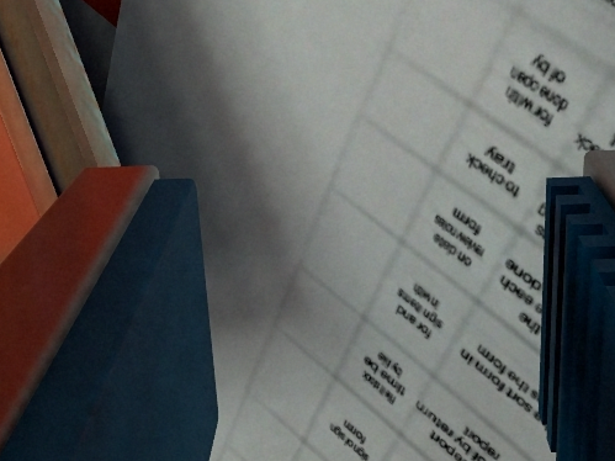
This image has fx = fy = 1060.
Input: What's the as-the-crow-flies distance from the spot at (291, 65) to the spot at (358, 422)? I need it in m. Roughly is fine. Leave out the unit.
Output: 0.06
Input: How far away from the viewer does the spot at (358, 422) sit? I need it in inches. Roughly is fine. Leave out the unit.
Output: 7
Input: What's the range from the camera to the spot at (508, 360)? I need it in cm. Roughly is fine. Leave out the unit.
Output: 15
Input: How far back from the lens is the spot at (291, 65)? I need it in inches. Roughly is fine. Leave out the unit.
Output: 6
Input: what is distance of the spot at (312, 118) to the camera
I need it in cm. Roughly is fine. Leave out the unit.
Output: 16
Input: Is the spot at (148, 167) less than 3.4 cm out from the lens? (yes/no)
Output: no
